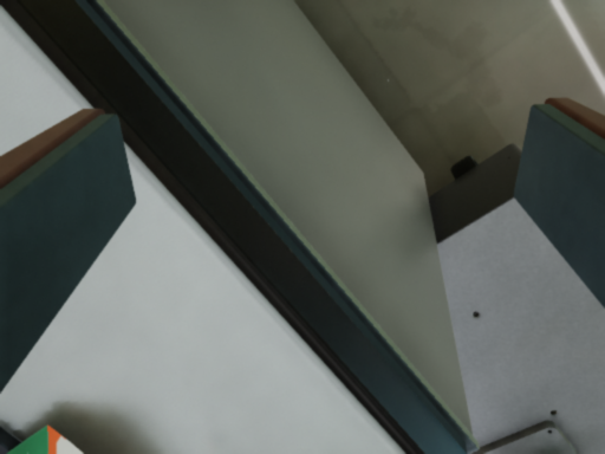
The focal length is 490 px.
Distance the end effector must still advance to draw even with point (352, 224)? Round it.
26 centimeters ahead.

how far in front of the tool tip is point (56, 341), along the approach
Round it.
Roughly 10 centimeters.

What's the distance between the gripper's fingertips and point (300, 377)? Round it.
Looks like 18 centimeters.

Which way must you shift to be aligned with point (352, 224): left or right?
Right, no doubt.

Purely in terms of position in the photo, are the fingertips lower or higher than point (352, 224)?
In the photo, the fingertips appear higher than point (352, 224).

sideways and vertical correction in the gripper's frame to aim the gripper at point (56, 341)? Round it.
It's 15 centimeters left and 16 centimeters down in the gripper's frame.

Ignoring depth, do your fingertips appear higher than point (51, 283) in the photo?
Yes.

